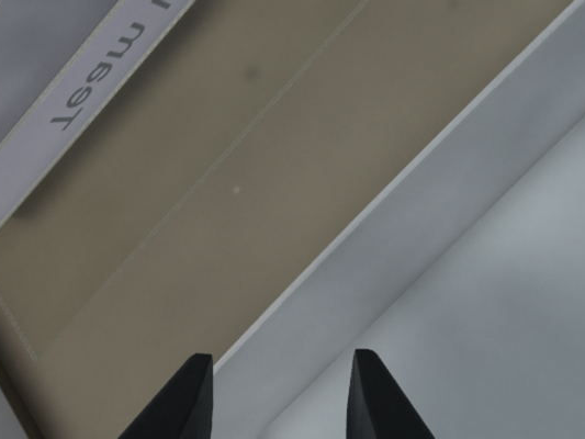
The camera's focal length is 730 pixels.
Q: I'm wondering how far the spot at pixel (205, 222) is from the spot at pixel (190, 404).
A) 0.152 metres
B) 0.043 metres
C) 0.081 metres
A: A) 0.152 metres
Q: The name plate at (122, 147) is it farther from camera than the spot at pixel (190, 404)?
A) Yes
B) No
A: A) Yes
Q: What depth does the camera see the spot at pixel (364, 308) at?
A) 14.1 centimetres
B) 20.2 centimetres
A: B) 20.2 centimetres
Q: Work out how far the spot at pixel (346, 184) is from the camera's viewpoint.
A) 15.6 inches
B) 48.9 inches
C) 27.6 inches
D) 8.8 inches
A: D) 8.8 inches
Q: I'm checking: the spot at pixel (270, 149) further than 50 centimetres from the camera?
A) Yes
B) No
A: B) No
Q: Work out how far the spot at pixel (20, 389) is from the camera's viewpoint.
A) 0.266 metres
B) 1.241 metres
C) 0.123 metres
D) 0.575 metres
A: A) 0.266 metres
